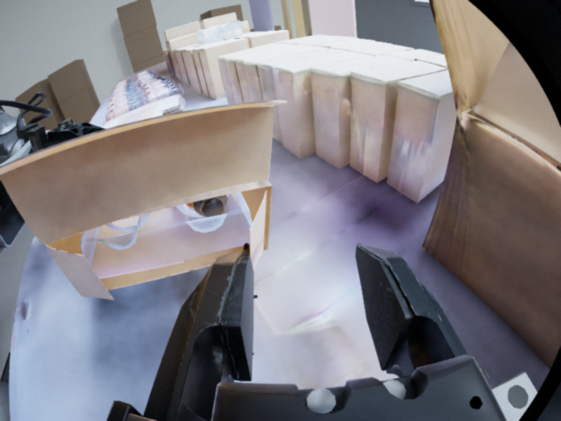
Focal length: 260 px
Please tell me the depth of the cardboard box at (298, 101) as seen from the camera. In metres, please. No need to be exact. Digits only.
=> 0.21
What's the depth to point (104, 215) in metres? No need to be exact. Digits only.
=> 0.07
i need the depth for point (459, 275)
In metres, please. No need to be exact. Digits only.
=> 0.13
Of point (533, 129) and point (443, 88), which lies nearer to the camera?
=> point (533, 129)
